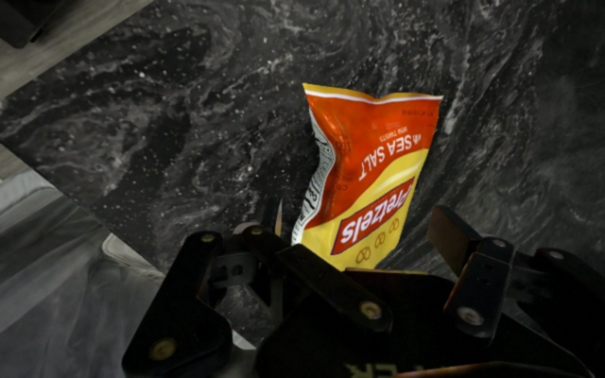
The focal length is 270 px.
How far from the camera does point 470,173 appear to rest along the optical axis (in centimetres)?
25.8

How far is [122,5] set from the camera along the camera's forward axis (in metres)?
0.790

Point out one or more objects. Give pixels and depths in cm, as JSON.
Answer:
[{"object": "chips packet", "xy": [361, 178], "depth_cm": 16.1}]

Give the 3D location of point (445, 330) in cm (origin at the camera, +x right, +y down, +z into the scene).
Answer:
(3.7, 3.7, 7.1)

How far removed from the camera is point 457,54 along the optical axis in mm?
208

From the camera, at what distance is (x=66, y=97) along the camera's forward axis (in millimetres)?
145

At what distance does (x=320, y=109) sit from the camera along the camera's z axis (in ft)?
0.485

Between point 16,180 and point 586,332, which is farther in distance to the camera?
point 16,180

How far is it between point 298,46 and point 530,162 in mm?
266

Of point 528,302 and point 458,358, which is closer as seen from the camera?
point 458,358

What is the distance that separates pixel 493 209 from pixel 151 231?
32.1 centimetres

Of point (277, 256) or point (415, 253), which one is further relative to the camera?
point (415, 253)

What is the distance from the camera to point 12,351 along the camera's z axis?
43.6 cm

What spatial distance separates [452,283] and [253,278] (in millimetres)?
74

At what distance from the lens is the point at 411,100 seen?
0.189 metres

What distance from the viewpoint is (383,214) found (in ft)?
0.649

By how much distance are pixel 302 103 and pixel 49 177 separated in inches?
6.14

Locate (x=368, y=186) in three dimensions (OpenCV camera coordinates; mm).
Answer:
(40, -1, 168)
